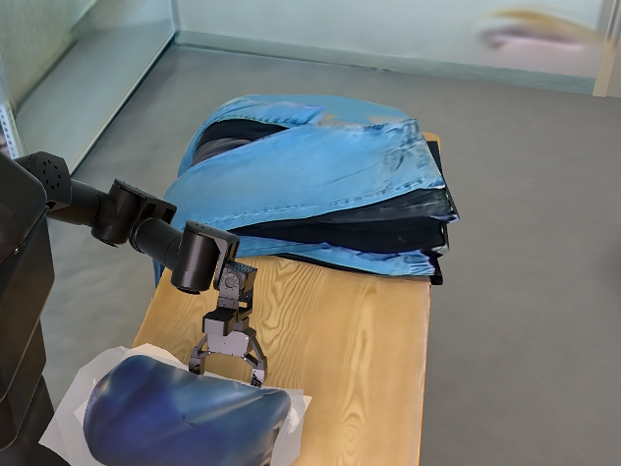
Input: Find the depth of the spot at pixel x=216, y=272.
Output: In this image, the depth of the spot at pixel x=216, y=272 is roughly 159 cm.
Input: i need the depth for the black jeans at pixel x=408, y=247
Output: The z-distance from the camera to the black jeans at pixel x=408, y=247 is 190 cm.
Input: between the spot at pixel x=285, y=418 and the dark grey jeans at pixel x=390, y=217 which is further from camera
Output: Between the dark grey jeans at pixel x=390, y=217 and the spot at pixel x=285, y=418, the one that lies farther from the camera is the dark grey jeans at pixel x=390, y=217.
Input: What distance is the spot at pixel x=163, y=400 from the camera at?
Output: The range from the camera to the spot at pixel x=163, y=400 is 152 cm.
